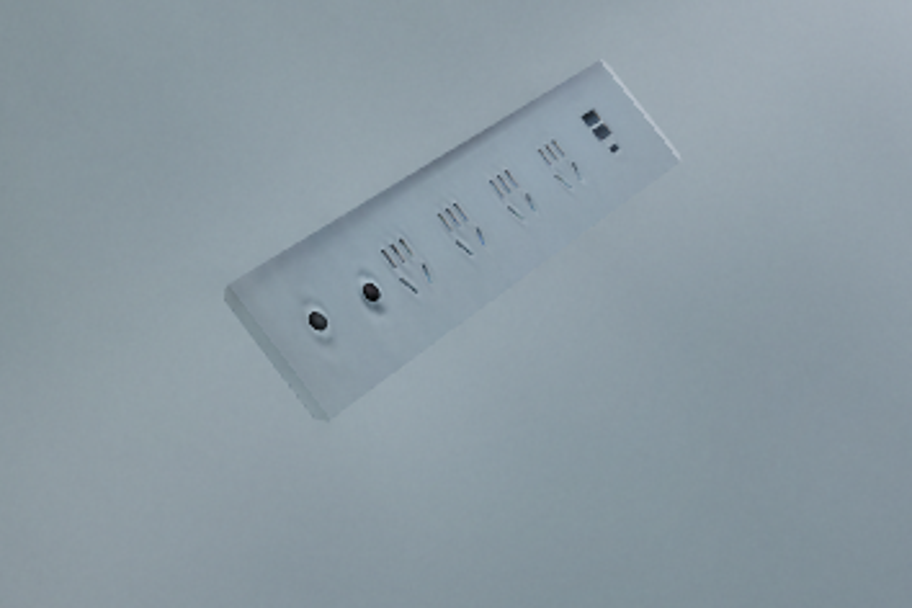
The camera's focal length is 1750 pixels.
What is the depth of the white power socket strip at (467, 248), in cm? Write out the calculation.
Actual size ≈ 6.9 cm
Edge pixels: (412, 173), (500, 293)
Size in the image = √((500 - 412)² + (293 - 173)²) = 149 px
Depth = focal length × actual size / size in the image = 1750 × 6.9 / 149 = 81.0 cm
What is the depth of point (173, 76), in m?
0.76
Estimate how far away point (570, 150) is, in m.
0.88
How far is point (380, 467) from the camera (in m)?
0.71
